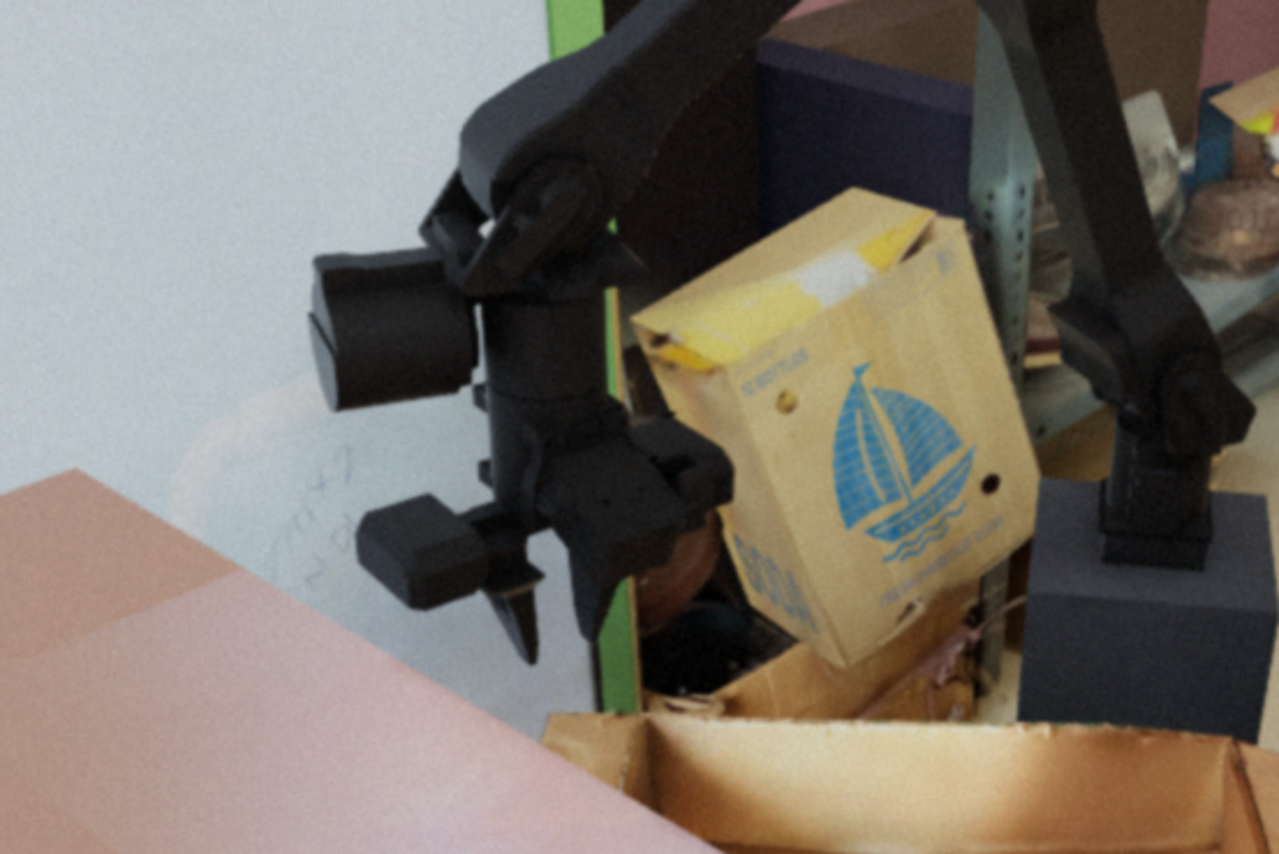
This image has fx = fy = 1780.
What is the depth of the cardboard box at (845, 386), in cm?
138.4
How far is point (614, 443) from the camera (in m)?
0.836
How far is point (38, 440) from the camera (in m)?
0.880
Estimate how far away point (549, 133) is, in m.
0.746
